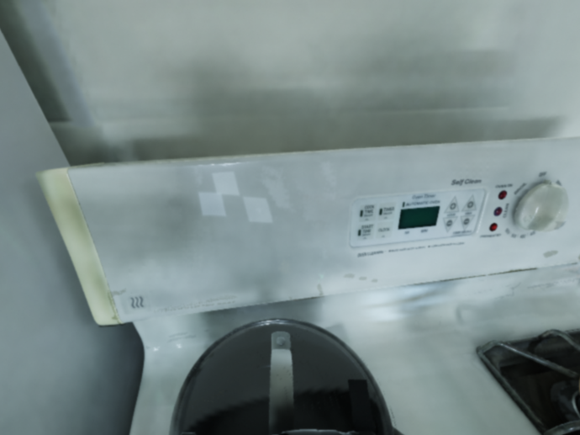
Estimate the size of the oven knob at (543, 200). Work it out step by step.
Physical size: about 5.3 cm
Edges: (538, 231), (547, 180)
Apparent size = sqrt((547 - 538)^2 + (231 - 180)^2) = 52 px
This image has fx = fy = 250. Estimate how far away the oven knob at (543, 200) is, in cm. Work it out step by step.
Distance from the camera = focal length * physical size / apparent size = 250 * 5.3 / 52 = 25.5 cm
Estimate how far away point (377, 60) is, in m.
0.367
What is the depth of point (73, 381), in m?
0.246
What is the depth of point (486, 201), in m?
0.265
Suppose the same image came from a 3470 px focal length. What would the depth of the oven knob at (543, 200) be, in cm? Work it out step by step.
Distance from the camera = focal length * physical size / apparent size = 3470 * 5.3 / 52 = 353.7 cm
